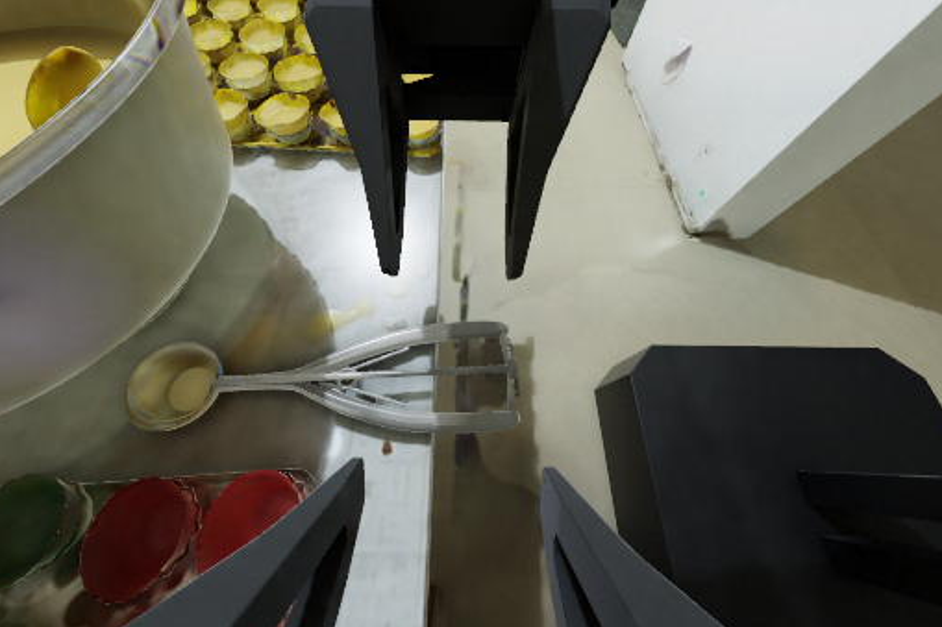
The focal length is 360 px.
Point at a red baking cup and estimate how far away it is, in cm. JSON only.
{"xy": [143, 507], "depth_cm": 16.6}
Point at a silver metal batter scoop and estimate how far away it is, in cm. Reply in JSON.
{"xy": [182, 370], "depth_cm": 20.4}
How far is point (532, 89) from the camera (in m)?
0.099
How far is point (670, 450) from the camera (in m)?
0.661
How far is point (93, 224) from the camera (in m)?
0.118
